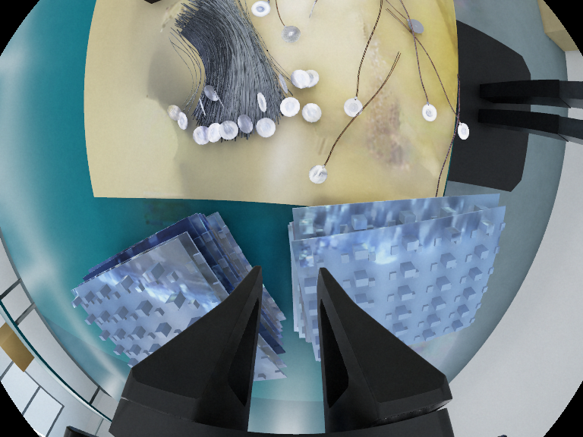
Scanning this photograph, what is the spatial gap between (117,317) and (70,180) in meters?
0.216

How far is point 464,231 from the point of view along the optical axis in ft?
0.493

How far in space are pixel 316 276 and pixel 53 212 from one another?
41.5cm

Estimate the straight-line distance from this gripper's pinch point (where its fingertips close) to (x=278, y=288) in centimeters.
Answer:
14.7

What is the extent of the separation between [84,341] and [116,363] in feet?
0.387

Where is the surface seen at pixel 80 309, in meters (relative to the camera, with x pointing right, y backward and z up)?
(-0.459, -0.323, -0.198)

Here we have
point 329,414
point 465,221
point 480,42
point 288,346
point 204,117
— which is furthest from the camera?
point 480,42

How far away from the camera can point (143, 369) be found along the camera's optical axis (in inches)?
1.40

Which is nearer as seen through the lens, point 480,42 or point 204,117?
point 204,117

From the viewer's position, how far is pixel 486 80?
50.2 centimetres

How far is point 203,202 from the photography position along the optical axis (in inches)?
8.29

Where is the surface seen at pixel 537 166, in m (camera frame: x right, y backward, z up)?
(1.508, -0.794, 0.318)

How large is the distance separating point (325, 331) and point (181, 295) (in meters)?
0.100

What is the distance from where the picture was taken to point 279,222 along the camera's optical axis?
215 mm

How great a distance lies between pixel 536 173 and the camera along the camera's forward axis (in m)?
0.812

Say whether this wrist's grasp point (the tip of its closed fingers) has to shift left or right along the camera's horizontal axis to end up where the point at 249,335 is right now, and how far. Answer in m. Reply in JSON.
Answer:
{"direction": "left", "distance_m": 0.017}

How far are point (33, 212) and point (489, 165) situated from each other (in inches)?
51.56

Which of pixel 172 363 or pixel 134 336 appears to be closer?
pixel 172 363

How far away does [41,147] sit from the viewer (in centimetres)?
18.8

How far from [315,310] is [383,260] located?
0.066 m

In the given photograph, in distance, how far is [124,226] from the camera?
0.228 m

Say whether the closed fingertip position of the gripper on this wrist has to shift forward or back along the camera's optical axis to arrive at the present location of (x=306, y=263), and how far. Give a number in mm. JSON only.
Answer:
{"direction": "forward", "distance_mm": 46}

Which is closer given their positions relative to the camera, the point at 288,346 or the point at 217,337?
the point at 217,337

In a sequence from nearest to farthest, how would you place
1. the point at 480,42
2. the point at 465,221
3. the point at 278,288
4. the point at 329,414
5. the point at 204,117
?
the point at 329,414 < the point at 465,221 < the point at 204,117 < the point at 278,288 < the point at 480,42

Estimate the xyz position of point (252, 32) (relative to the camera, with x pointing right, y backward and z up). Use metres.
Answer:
(-0.031, -0.140, 0.150)

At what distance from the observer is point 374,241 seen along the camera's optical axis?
157 millimetres

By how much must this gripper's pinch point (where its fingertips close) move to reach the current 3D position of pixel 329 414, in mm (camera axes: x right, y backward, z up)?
(15, 44, -47)
